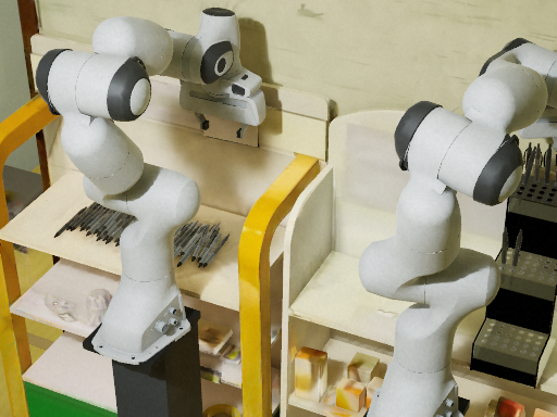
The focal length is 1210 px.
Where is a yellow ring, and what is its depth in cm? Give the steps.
Position in the image: (234, 411)
Endpoints: (204, 410), (238, 410)
Apparent size = 238 - 204 = 34 px
Actual size ~ 8.5 cm
Depth = focal length * actual size / apparent size = 1210 * 8.5 / 34 = 302.5 cm
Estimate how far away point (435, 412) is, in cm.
228.6
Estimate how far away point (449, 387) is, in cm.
231.6
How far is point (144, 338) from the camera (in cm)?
251.2
